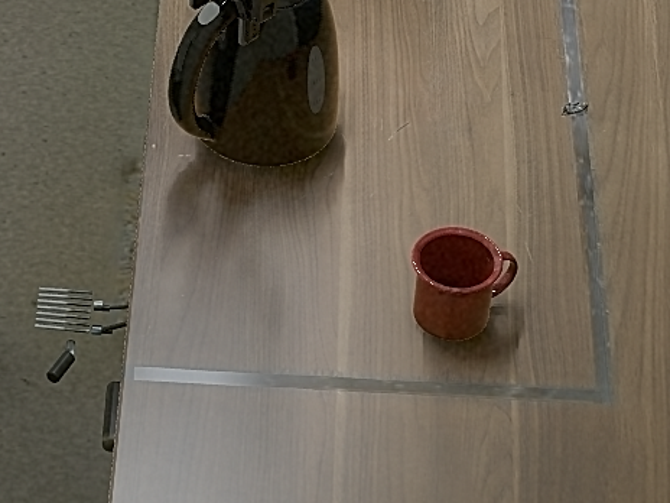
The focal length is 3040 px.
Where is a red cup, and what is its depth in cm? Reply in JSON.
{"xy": [445, 266], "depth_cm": 312.1}
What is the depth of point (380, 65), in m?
3.407
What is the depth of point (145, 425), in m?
2.980
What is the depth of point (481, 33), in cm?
345.7
